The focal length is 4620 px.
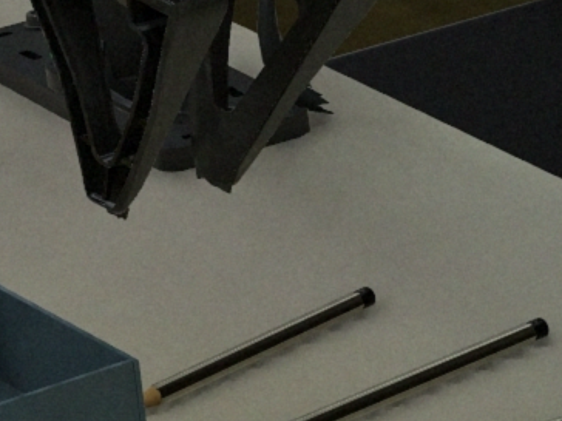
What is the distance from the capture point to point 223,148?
1217 millimetres

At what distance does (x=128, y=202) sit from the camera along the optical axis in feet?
3.894

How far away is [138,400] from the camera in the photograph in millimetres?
1439

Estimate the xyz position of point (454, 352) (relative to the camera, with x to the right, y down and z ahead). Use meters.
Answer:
(0.061, 0.050, 1.628)

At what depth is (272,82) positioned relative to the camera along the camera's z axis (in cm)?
120.1

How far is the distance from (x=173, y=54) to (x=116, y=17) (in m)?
0.760

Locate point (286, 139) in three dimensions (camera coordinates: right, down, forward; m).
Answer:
(0.002, -0.029, 1.873)

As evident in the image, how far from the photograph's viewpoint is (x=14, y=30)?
201.9cm

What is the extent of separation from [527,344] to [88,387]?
0.260 meters

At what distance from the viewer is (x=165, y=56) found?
1.146 metres

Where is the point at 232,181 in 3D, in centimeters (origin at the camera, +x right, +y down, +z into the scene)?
(-1.3, -0.8, 121.8)

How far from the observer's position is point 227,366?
164.6 cm

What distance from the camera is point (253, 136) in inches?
47.57

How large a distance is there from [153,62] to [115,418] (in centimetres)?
30.0

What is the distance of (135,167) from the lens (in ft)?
3.861
